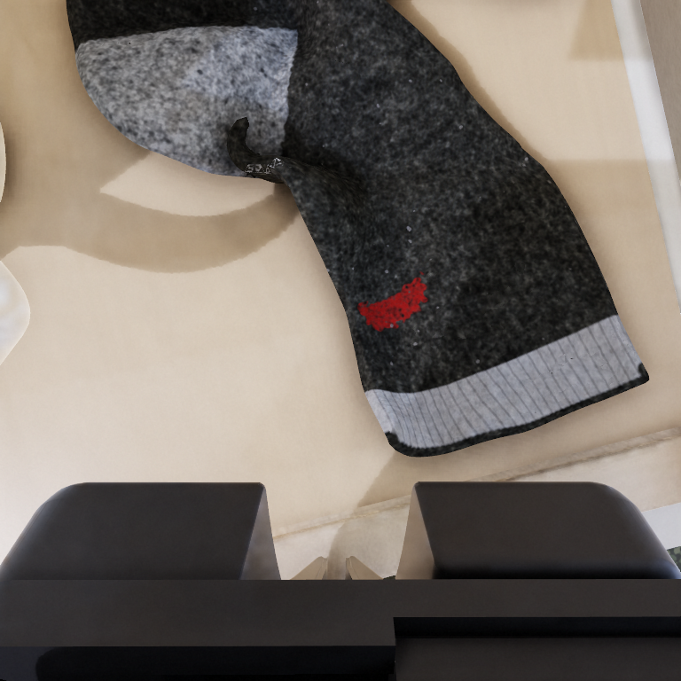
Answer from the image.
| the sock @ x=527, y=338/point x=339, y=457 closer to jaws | point x=339, y=457 |
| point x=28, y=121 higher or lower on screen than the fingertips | higher |
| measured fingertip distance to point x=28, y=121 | 0.15 m |
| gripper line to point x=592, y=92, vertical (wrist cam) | up 0.12 m |
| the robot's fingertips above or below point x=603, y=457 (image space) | below |
